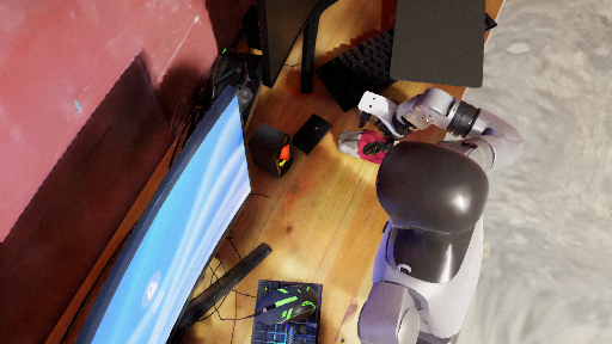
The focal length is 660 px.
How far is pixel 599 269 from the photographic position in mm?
2043

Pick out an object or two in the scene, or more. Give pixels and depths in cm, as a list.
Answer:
- keyboard (367, 60): 155.4 cm
- curved monitor (208, 186): 108.4 cm
- small black speaker (273, 154): 136.7 cm
- black gaming mouse (285, 311): 123.0 cm

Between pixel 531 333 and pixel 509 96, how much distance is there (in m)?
0.87

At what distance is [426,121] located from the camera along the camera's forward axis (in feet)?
4.09

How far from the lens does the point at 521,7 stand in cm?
257.2

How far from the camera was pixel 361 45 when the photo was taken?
157.6cm

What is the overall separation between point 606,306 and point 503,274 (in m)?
0.31

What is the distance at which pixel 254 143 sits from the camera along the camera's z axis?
1.38m

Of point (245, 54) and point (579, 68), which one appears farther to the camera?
point (579, 68)

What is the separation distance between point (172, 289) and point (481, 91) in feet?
5.35

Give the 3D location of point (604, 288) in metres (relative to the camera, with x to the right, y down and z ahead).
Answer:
(0.916, 0.358, 2.013)

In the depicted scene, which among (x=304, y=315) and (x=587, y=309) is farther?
(x=587, y=309)

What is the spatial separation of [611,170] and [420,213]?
1.65 meters

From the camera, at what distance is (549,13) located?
100.20 inches

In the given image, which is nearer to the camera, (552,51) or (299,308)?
(299,308)

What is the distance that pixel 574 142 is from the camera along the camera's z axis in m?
2.27

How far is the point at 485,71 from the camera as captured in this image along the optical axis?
2443mm

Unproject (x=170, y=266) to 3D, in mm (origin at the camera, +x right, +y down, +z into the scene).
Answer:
(-219, 153, 1057)
